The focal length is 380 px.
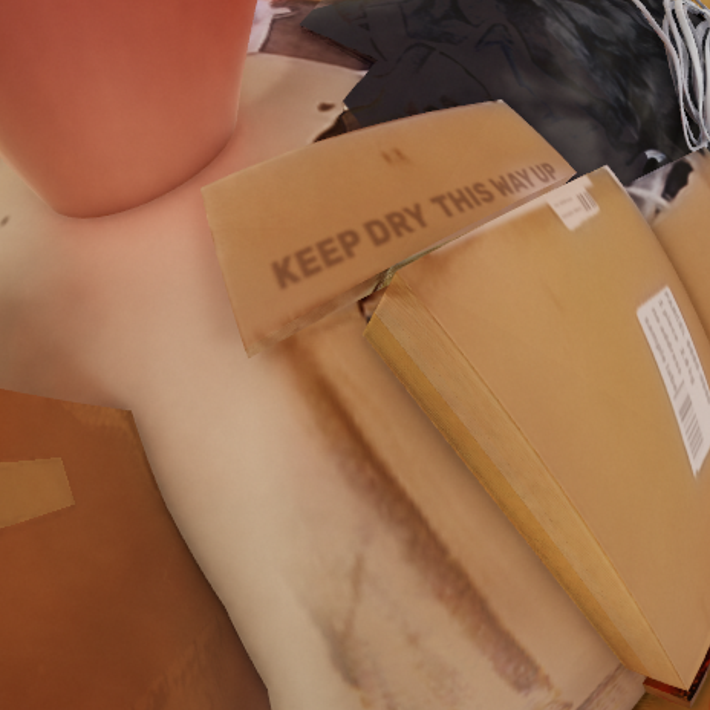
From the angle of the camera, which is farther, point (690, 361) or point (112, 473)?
point (690, 361)

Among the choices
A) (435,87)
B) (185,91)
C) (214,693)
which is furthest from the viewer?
(435,87)

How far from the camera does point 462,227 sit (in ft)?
0.647

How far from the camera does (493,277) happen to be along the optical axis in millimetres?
170

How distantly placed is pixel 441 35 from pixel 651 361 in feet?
1.238

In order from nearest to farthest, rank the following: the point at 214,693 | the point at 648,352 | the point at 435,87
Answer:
the point at 214,693
the point at 648,352
the point at 435,87

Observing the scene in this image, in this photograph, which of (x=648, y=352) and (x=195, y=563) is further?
(x=648, y=352)

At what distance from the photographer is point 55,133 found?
0.135 meters

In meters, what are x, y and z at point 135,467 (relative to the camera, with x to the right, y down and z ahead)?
(-0.114, 0.058, 0.167)

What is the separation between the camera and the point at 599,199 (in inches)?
8.88

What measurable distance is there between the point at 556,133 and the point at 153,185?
13.52 inches

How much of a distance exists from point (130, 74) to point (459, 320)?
204 millimetres

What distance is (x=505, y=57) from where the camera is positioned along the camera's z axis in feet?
0.901

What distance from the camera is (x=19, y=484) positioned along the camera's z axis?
7.4 cm

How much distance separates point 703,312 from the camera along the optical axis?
0.232 m

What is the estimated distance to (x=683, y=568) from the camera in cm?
14.9

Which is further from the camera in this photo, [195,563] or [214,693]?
[195,563]

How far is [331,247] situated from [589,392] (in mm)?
153

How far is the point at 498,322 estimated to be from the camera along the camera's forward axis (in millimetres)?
164

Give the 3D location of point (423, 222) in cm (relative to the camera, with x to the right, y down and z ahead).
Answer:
(3.7, -7.2, 19.5)

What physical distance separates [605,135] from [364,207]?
0.273 meters

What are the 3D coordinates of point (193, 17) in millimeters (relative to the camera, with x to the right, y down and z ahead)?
(-83, -166, 122)

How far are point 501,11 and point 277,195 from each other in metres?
0.361
